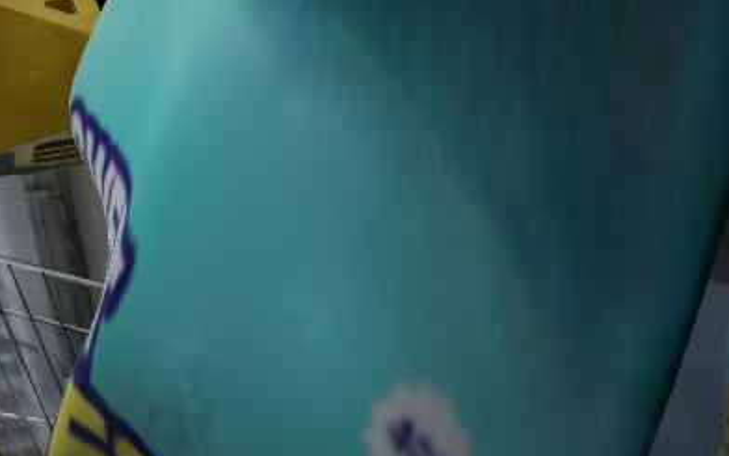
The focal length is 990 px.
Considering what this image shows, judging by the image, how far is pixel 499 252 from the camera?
2.87 inches

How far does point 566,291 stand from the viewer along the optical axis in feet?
0.207

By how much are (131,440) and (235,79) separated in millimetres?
45

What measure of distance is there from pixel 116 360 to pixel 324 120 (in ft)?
0.128

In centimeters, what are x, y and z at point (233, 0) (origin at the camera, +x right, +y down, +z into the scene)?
(-1.5, -2.6, 11.5)

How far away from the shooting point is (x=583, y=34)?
5.9 centimetres

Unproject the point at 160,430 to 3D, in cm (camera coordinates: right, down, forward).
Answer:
(-2.3, 2.3, 11.1)

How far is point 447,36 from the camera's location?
8.0 centimetres

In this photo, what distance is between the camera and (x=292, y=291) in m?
0.099

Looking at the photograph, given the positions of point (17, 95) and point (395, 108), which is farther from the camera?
point (17, 95)

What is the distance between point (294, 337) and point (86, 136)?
0.075m

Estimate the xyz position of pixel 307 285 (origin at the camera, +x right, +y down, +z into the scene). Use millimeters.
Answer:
(-6, 6, 98)

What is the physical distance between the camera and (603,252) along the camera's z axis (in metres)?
0.058

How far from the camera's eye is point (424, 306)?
0.084 m

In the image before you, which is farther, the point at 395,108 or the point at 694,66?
the point at 395,108

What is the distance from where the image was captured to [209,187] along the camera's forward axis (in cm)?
10.8

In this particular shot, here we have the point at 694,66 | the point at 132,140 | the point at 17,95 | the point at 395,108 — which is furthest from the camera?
the point at 17,95

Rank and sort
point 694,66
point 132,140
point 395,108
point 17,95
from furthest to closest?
point 17,95
point 132,140
point 395,108
point 694,66

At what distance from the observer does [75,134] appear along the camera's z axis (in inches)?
6.53

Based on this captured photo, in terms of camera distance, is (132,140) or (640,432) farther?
(132,140)

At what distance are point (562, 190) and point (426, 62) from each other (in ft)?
0.081

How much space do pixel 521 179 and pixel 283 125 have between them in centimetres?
4.0

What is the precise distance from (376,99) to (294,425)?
0.033 meters
